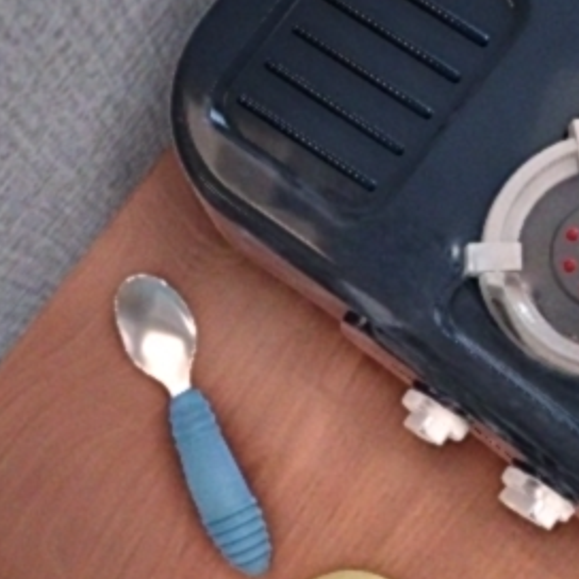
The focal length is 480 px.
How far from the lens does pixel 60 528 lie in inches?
7.63

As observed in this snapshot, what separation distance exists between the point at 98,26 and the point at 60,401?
0.465ft

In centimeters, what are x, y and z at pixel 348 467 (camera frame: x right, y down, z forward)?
(2.6, 8.0, 18.9)

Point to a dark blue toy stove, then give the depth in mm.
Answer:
(426,98), 186 mm

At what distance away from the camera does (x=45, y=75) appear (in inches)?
7.10

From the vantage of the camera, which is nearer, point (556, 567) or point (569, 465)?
point (569, 465)

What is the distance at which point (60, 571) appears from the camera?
18.8cm

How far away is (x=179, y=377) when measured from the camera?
0.203 meters

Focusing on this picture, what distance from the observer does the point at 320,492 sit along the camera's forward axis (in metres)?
0.187

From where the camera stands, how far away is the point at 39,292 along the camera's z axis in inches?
9.06

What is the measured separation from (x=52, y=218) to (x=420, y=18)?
0.160 m

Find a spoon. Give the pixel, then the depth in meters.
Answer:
[222,505], 0.174 meters

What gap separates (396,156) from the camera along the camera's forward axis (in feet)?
0.593

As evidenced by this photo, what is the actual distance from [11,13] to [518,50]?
0.158 meters

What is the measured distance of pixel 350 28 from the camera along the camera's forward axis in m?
0.196

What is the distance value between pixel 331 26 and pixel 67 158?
109mm

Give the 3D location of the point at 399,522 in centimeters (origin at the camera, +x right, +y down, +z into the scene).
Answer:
(4.7, 10.2, 18.0)
